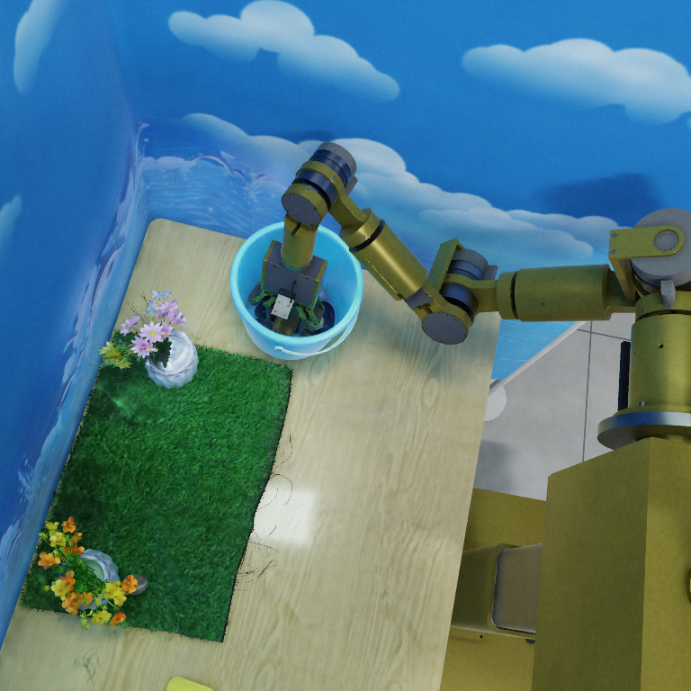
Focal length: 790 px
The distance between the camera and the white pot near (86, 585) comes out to 3.9 ft.
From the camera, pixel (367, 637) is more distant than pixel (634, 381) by 1.1 ft.
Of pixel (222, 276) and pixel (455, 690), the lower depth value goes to pixel (222, 276).
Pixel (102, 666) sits 4.1 ft from the camera.
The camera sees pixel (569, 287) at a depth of 3.7 ft.
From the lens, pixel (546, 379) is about 7.6 ft away.
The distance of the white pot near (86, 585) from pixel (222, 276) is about 1.9 ft.
